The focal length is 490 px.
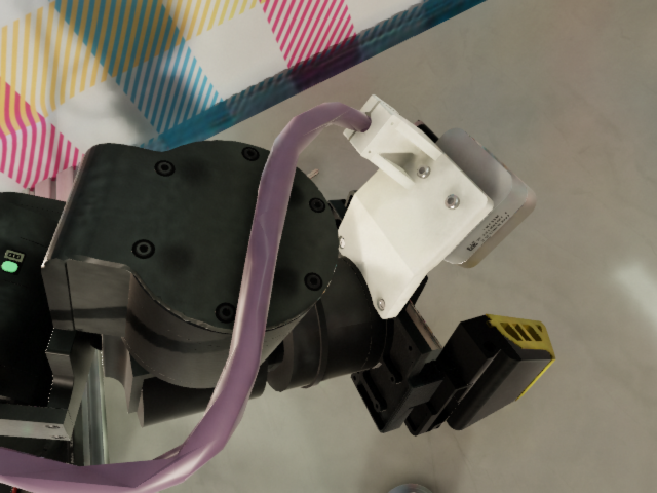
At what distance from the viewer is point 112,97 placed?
0.533m

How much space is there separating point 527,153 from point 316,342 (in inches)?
11.59

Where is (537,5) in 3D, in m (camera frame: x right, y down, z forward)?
(0.212, -0.245, 0.494)

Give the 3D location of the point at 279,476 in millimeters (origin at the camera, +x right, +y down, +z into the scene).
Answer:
(-34, 158, 335)

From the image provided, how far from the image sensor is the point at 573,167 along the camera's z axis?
1.278 ft

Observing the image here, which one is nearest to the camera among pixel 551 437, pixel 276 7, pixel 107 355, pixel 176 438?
pixel 107 355

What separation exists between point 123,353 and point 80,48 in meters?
0.429

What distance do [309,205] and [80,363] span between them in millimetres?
101

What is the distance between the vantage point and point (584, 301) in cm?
33.5

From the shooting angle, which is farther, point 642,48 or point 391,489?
point 642,48

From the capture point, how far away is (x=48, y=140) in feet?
1.798

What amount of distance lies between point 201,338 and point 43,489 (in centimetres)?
5.1

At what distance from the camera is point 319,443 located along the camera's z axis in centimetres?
33.9

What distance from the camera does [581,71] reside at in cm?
43.6

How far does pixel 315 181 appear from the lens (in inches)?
18.14

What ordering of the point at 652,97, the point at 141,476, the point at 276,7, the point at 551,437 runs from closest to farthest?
the point at 141,476, the point at 551,437, the point at 652,97, the point at 276,7

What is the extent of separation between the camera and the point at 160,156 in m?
0.127

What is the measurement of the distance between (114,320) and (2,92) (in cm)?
47.7

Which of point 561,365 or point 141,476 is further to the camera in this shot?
point 561,365

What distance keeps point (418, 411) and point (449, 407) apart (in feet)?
0.053

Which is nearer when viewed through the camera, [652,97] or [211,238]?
[211,238]

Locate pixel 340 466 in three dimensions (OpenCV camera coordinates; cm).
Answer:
(0.8, 14.8, 32.7)

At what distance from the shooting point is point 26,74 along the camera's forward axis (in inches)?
19.11
